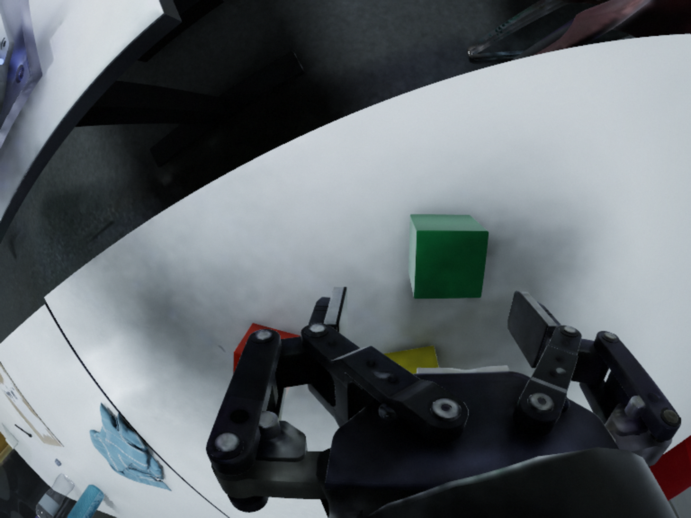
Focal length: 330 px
Find the distance between the green block at (460, 258) and the camera.
208 millimetres
Could you estimate how far the plastic water bottle at (58, 490) is from the camera?
602 millimetres
the depth at the blue cloth at (113, 446)?
433 millimetres
Estimate the distance from the camera to the blue drink can at (95, 494).
592 millimetres
What's the camera depth reading for the point at (571, 161)?
218 millimetres
What's the camera depth reading for the point at (631, 283)?
247 millimetres
What's the distance to the point at (85, 465) from the camera position?
560 millimetres
